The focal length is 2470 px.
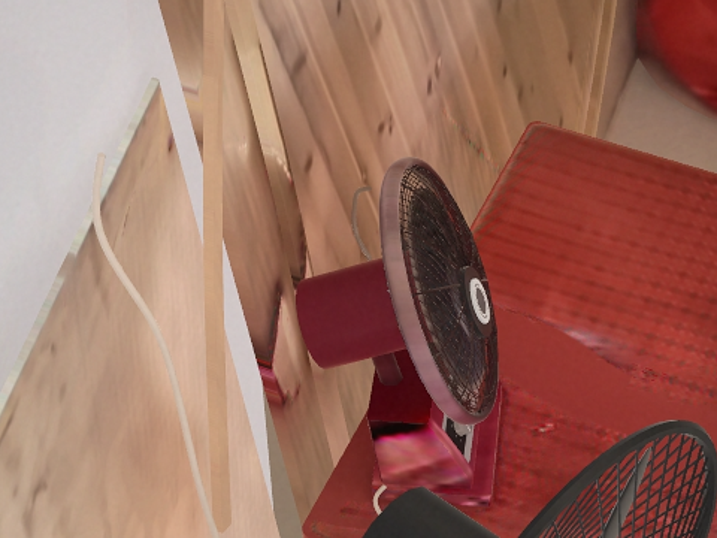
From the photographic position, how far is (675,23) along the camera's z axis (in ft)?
13.755

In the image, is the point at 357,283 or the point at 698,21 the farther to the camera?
the point at 698,21

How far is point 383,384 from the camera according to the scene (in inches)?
110.04

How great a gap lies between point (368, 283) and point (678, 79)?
5.540ft

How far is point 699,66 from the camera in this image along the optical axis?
4.184m

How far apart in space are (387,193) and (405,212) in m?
0.028

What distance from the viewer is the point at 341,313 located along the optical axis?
105.08 inches

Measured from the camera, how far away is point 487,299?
272.0cm

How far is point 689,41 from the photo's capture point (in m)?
4.181

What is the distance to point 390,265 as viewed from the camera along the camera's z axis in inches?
100.42

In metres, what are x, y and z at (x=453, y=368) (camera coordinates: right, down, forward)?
(0.099, 0.104, 2.591)

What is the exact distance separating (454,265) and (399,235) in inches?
4.10

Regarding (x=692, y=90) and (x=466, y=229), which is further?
(x=692, y=90)

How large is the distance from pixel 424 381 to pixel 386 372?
0.675 feet

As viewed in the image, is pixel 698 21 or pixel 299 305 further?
pixel 698 21

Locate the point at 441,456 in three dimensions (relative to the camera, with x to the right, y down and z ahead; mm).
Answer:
(93, 211, 2781)

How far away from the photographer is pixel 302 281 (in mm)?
2718

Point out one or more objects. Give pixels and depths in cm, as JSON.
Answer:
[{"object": "red table fan", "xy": [372, 305], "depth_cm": 265.7}]
